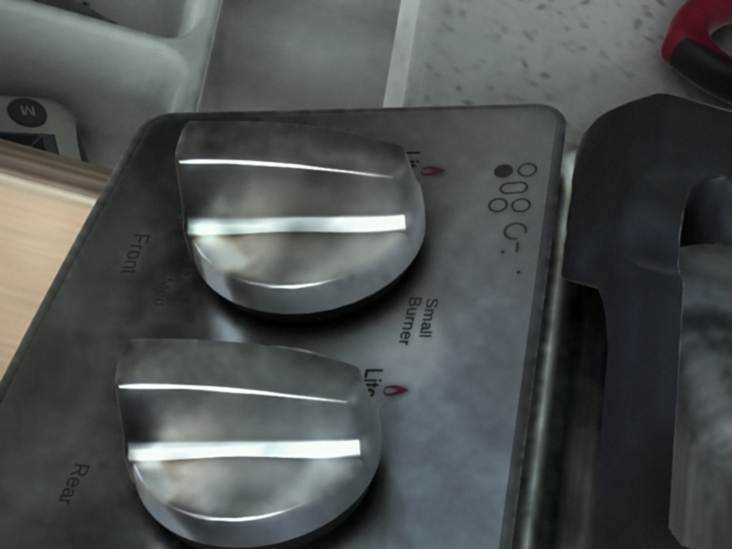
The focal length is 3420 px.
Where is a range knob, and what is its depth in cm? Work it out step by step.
Pixel: (295, 246)
Endpoints: (183, 221), (425, 221)
Size in pixels = 425 − 183 = 242 px
True size ≈ 5.5 cm
Distance = focal length × true size ÷ size in pixels = 3420 × 5.5 ÷ 242 = 77.7 cm
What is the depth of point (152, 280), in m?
0.789
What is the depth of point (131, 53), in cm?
99.9
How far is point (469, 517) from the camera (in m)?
0.728
